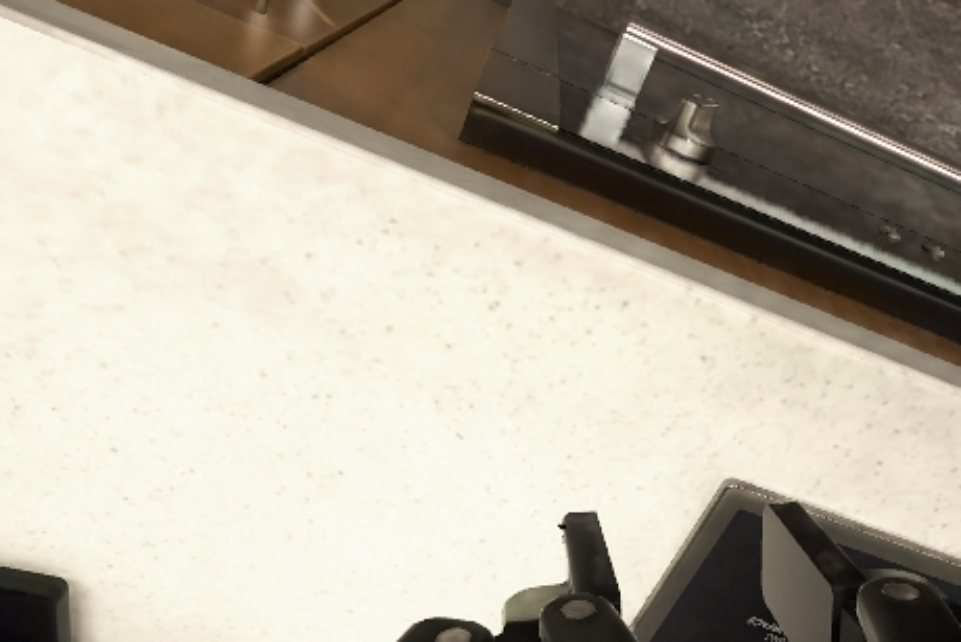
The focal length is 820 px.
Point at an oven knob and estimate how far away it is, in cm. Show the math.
Pixel: (673, 134)
Opposite edges: (676, 154), (703, 98)
Size in pixels = √((703 - 676)² + (154 - 98)²) = 62 px
Actual size ≈ 3.5 cm
Depth = focal length × actual size / size in pixels = 820 × 3.5 / 62 = 46.3 cm
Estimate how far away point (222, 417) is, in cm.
32.1
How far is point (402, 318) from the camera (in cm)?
29.9
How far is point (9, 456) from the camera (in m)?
0.333
